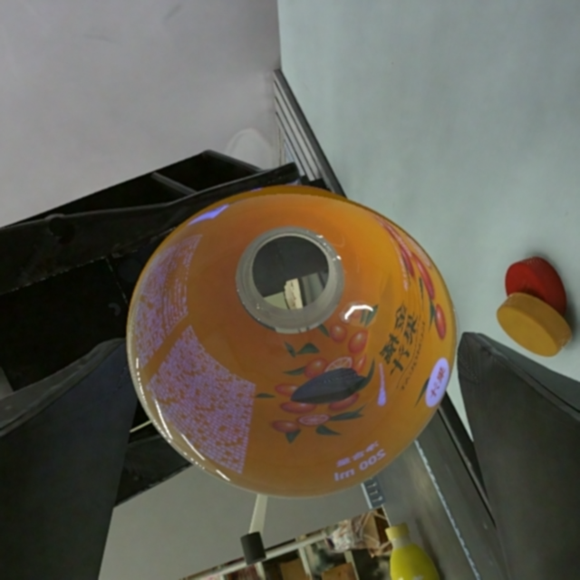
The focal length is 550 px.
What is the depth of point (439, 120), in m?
0.372
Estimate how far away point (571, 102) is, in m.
0.249
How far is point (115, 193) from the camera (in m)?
0.206
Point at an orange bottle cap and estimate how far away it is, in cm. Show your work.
Position in the image: (526, 315)
Endpoints: (504, 300), (561, 348)
Span in the image = sqrt((561 - 504)^2 + (348 - 300)^2) = 75 px
Real span ≈ 3.8 cm
Depth = focal length * real span / span in the image = 550 * 3.8 / 75 = 27.9 cm
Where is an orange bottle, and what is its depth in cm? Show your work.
Position in the image: (236, 309)
Endpoints: (144, 268), (433, 413)
Span in the image = sqrt((433 - 144)^2 + (413 - 268)^2) = 323 px
Real span ≈ 6.0 cm
Depth = focal length * real span / span in the image = 550 * 6.0 / 323 = 10.2 cm
